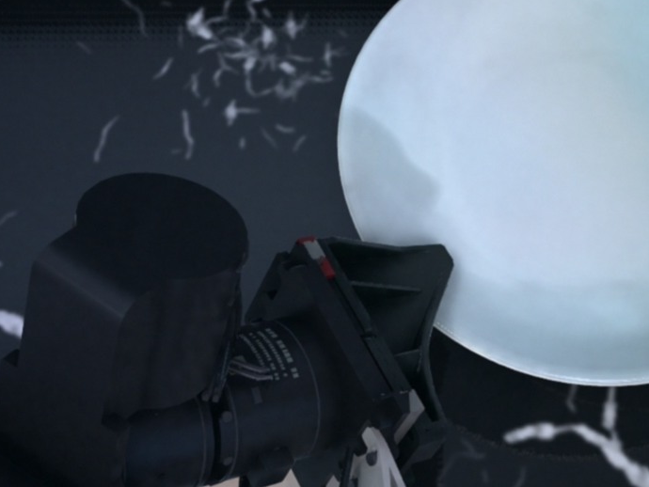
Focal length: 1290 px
[request] In this picture, how far from the camera is pixel 303,171, in centimetres? Format: JSON
[reply] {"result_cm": 69.3}
[request] distance from camera to pixel 558,56, in centimetres? Format: JSON
[reply] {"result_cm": 64.9}
[request] For this image, determine the depth of pixel 596,116. (in centimetres) Format: JSON
[reply] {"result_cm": 63.7}
[request] What depth would a depth sensor at the camera report for pixel 259,145, in centimetres? Format: JSON
[reply] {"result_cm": 70.2}
[request] Which one is closer to the lens, pixel 262,35 or pixel 284,337, in this image? Format: JSON
[reply] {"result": "pixel 284,337"}
[request] Tell me if pixel 376,49 is beyond 90 centimetres from the camera. Format: JSON
[reply] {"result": false}
